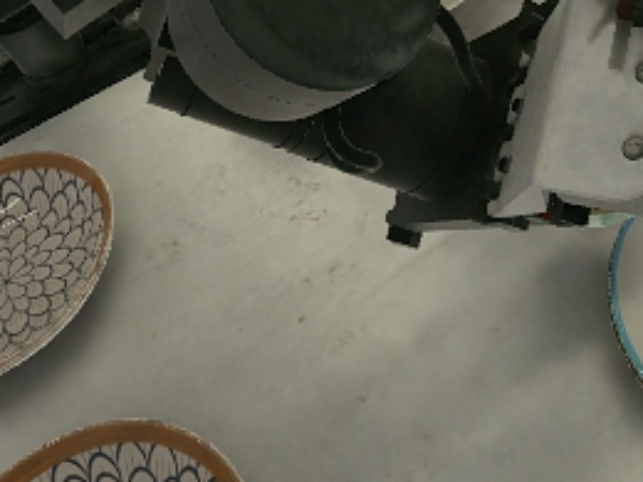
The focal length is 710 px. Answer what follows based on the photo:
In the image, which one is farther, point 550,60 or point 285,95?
point 550,60

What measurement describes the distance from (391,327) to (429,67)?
0.859 feet

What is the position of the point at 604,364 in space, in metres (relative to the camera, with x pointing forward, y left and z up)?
(0.406, -0.168, -0.074)

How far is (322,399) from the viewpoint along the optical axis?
0.45 metres

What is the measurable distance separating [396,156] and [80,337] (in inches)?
14.71

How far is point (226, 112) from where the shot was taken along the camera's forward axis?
225mm

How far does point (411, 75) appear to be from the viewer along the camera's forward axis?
226 millimetres

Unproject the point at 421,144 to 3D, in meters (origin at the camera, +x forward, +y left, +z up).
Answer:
(0.232, -0.034, 0.032)

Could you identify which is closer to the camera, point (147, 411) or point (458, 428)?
point (458, 428)

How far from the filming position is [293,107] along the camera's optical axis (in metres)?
0.18

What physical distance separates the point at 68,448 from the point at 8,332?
0.14 metres

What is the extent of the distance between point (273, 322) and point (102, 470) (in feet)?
0.43

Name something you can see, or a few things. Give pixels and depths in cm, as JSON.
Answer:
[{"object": "petal plate", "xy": [25, 283], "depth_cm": 57.4}]

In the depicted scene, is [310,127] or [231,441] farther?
[231,441]

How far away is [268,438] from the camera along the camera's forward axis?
45.1 cm

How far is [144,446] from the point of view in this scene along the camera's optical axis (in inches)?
17.35

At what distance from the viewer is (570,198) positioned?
190 millimetres

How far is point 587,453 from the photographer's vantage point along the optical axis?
38.4 centimetres
